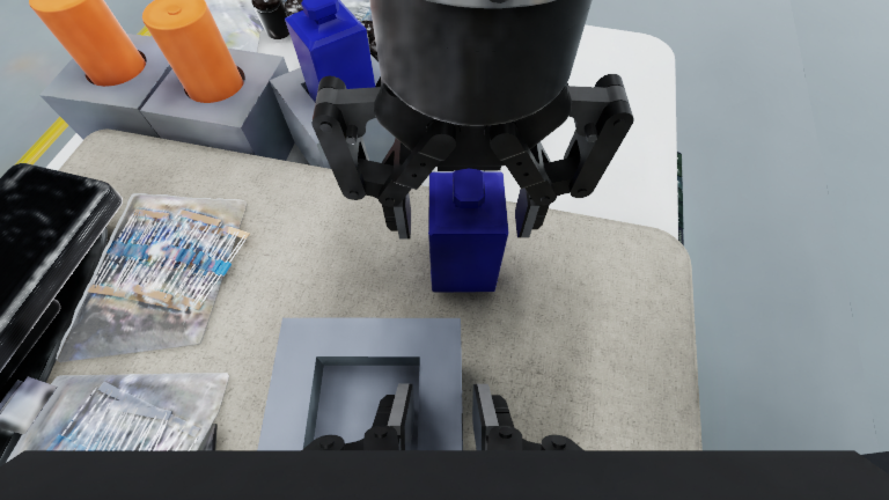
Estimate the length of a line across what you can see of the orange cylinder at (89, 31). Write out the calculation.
Actual size ≈ 4.6 cm
Edge pixels: (67, 51), (112, 13)
Size in pixels = √((112 - 67)² + (51 - 13)²) = 59 px
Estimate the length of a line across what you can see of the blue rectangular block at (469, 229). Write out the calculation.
Actual size ≈ 4.4 cm
Edge pixels: (428, 231), (507, 229)
Size in pixels = √((507 - 428)² + (231 - 229)²) = 79 px
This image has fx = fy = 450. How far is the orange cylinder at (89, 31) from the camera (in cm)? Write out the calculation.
Depth = focal length · actual size / size in pixels = 450 · 4.6 / 59 = 35.1 cm
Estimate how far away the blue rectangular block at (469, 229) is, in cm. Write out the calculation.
Depth = focal length · actual size / size in pixels = 450 · 4.4 / 79 = 25.1 cm
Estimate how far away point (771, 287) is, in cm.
114.4
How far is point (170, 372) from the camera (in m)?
0.29
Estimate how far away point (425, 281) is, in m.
0.32
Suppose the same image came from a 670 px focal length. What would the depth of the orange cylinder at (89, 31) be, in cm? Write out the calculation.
Depth = focal length · actual size / size in pixels = 670 · 4.6 / 59 = 52.2 cm
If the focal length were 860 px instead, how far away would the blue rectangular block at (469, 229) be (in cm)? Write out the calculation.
Depth = focal length · actual size / size in pixels = 860 · 4.4 / 79 = 47.9 cm
